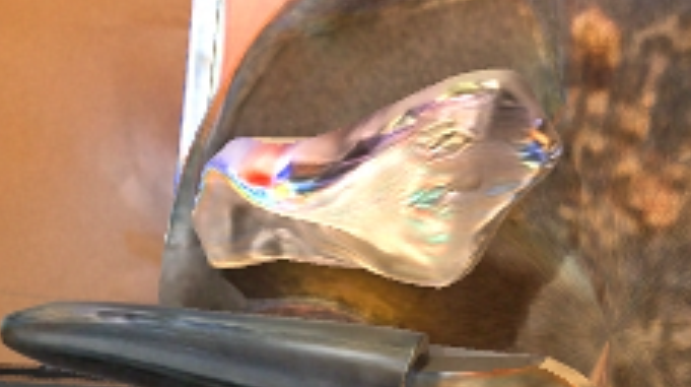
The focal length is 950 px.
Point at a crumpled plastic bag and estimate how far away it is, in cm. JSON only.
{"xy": [281, 193], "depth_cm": 30.9}
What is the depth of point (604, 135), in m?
0.36
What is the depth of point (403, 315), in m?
0.38
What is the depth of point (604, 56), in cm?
36.3
